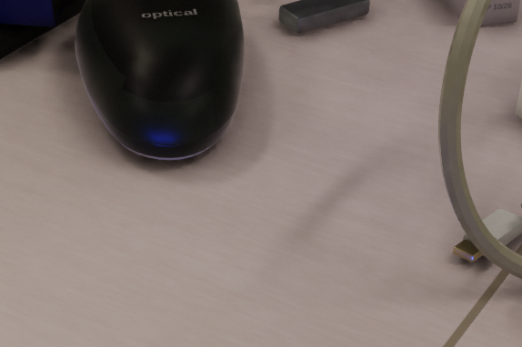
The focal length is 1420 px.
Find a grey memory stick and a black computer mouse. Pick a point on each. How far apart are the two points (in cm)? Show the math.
Grey memory stick: at (302, 14), depth ≈ 57.4 cm
Black computer mouse: at (169, 41), depth ≈ 50.1 cm
Difference in the image plane ≈ 6.3 cm
Depth difference = 57.4 - 50.1 = 7.3 cm
Straight-line distance = sqrt(difference in the image plane^2 + depth difference^2) = sqrt(6.3^2 + 7.3^2) = 9.6 cm
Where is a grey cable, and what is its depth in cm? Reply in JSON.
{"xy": [454, 189], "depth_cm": 41.7}
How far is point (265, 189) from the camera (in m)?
0.49
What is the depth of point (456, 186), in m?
0.42
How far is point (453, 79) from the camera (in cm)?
40.3
